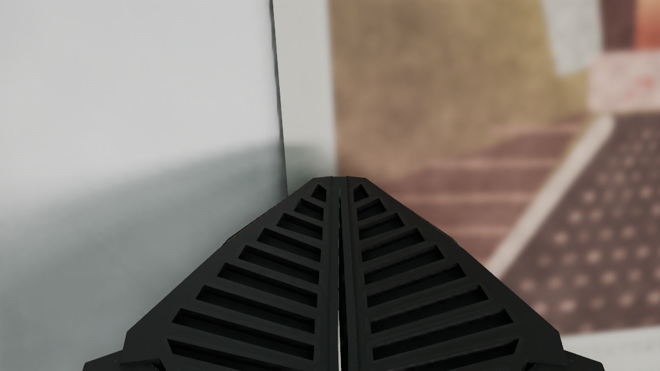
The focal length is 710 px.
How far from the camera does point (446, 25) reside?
5.27 inches

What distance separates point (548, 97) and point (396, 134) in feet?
0.10

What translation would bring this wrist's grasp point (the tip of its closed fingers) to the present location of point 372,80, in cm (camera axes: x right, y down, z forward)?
(0.6, -3.0, 1.2)

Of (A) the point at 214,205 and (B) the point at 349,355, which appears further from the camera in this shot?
(A) the point at 214,205

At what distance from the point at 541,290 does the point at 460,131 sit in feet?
0.13

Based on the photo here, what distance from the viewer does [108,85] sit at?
0.13 m

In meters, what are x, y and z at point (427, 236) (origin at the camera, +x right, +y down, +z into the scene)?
(0.014, 0.007, 0.102)

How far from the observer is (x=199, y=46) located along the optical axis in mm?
130

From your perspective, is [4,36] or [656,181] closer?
[4,36]

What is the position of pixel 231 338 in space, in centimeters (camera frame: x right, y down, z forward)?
(-1.2, 1.9, 8.7)

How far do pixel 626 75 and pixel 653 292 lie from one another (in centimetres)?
4.8

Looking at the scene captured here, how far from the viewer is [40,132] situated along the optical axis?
12.9cm

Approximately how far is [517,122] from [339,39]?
0.128 feet

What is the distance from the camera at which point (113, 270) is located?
137mm

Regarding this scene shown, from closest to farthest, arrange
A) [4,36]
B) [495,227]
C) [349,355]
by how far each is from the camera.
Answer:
1. [349,355]
2. [4,36]
3. [495,227]

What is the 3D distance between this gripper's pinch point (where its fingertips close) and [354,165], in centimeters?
2.1

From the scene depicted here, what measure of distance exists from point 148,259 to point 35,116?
1.33 inches

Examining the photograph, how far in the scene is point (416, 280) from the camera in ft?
0.31

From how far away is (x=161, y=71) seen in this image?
0.428 feet

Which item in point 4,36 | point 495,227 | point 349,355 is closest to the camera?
point 349,355

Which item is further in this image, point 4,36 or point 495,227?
point 495,227

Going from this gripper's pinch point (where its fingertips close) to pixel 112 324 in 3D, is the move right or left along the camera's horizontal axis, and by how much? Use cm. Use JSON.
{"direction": "left", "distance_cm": 4.4}

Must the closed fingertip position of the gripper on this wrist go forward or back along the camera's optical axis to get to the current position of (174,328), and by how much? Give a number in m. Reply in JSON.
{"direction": "back", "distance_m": 0.036}

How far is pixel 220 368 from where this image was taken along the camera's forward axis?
8.1 centimetres

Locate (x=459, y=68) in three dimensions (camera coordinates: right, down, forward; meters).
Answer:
(0.025, -0.022, 0.136)

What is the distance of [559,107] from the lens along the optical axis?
141 millimetres

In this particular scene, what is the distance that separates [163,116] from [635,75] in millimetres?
93
